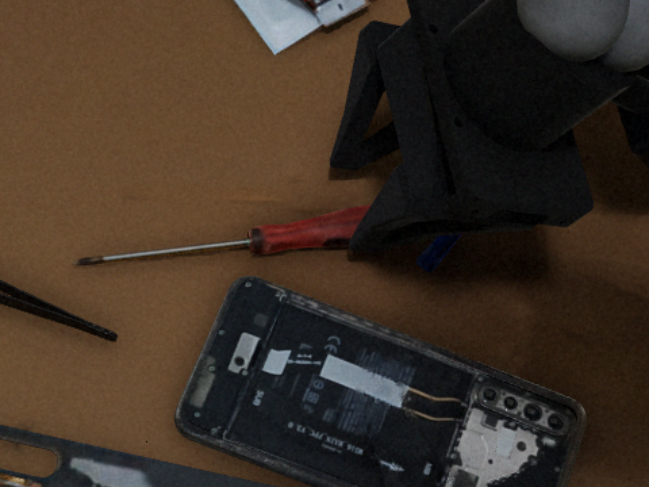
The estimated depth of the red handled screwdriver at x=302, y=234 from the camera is 0.634 m.
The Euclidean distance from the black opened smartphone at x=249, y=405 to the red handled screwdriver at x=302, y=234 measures 0.079 m.
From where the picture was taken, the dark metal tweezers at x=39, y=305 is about 0.609 m away.
